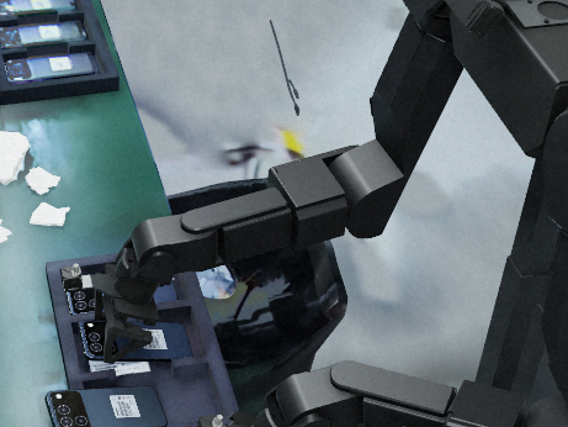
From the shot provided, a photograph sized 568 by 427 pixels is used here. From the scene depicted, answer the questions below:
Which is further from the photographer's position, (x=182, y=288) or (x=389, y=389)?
(x=182, y=288)

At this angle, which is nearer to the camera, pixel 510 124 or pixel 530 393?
pixel 510 124

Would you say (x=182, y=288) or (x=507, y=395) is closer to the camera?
(x=507, y=395)

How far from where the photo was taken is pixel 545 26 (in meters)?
1.372

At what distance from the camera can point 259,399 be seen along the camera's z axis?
229.5 centimetres

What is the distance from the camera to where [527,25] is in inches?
53.83

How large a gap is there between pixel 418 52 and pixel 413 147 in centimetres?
15.1

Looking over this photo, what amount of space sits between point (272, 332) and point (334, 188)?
0.637 m

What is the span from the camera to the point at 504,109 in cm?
141.5

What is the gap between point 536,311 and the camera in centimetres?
168.7

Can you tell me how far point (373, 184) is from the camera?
1729mm

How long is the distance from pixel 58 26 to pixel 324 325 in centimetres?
79.6

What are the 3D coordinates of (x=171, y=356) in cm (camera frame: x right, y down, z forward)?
(-16.1, 20.4, 178.0)

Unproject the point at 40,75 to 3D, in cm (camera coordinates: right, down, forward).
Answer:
(-45.4, -25.6, 230.4)

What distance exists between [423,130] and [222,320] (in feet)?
2.562

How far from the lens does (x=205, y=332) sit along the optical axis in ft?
5.945

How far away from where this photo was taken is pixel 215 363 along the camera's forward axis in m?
1.768
